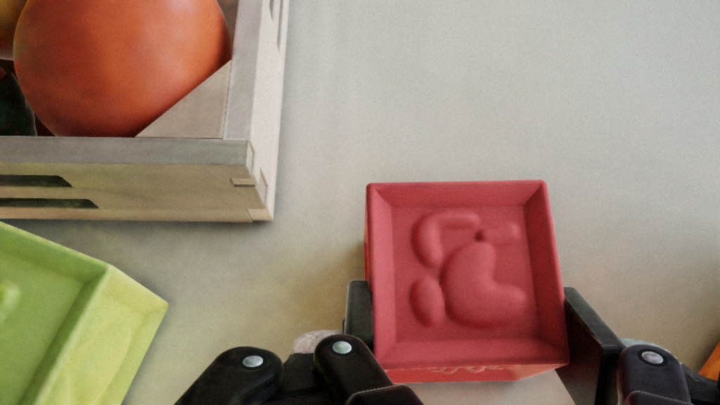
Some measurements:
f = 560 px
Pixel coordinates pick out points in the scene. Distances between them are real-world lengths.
The Euclidean distance from point (x=300, y=72) to point (x=73, y=294) measures one hundred thirty-one millimetres.
The red cube at (x=472, y=275) sits one hundred fifty-seven millimetres from the camera.
Of point (x=300, y=72) and point (x=222, y=130), the shallower in depth is point (x=222, y=130).
In camera coordinates, point (x=545, y=261) has a depth of one hundred fifty-nine millimetres.
A straight line from point (x=222, y=130) to the red cube at (x=472, y=275) would be eighty-six millimetres long.
Comparing how far point (x=576, y=258) and point (x=139, y=184) are from the camera, the farther is point (x=576, y=258).
The distance from the camera to point (x=73, y=294) is one hundred fifty-seven millimetres.
The segment joining point (x=139, y=184) and point (x=576, y=258) has a length of one hundred sixty millimetres.
